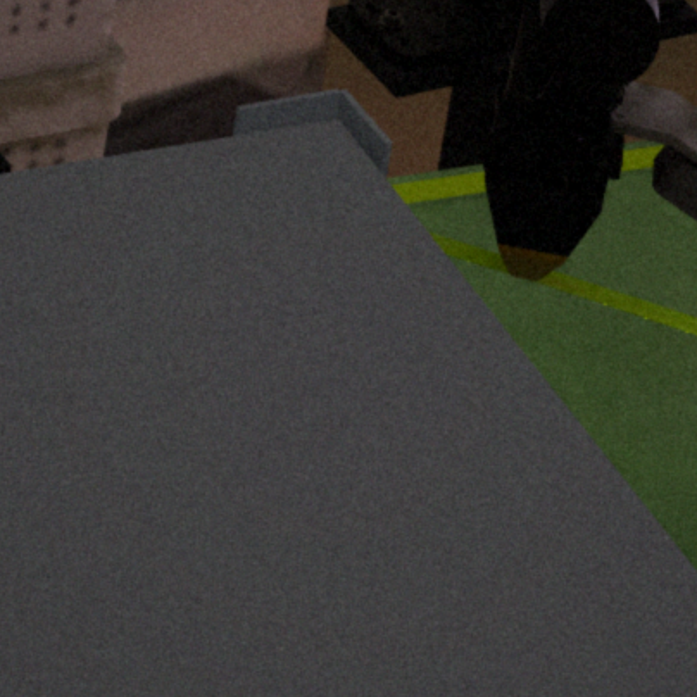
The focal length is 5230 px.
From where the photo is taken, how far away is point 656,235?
2.897 metres

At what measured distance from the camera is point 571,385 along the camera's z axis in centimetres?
277.3

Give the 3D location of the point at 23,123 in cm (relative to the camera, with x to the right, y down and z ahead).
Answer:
(-23.4, -16.2, 376.3)

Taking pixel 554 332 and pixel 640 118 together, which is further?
pixel 554 332

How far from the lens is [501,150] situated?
2594 mm

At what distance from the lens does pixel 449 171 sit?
292.1 centimetres

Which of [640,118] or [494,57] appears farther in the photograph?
[494,57]

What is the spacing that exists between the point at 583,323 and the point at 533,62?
285mm

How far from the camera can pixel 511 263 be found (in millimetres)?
2629

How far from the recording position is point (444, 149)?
311.6cm

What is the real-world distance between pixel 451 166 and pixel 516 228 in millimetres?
507

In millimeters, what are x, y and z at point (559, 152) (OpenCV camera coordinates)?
(104, -96, 2571)

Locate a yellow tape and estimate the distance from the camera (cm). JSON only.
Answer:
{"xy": [609, 295], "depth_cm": 266.3}

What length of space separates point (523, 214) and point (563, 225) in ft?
0.067

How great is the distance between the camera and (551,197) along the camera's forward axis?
2.599 metres

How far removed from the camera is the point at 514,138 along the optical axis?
2569 millimetres
